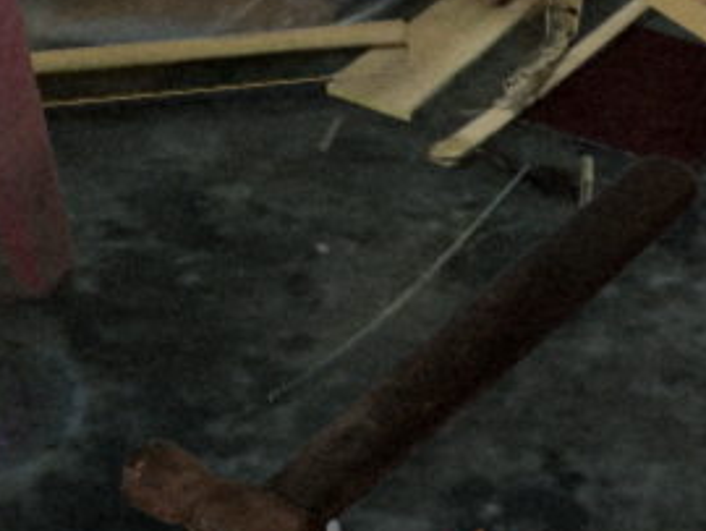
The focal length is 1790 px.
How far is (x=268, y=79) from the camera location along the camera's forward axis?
0.870 meters

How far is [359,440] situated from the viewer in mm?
647

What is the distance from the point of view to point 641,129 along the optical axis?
0.860 metres

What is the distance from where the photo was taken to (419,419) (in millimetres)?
662

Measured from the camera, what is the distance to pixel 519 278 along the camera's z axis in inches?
28.49

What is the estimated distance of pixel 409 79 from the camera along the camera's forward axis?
2.907 ft

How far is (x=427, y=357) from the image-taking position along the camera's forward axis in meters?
0.684

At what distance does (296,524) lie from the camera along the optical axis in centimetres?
61.1
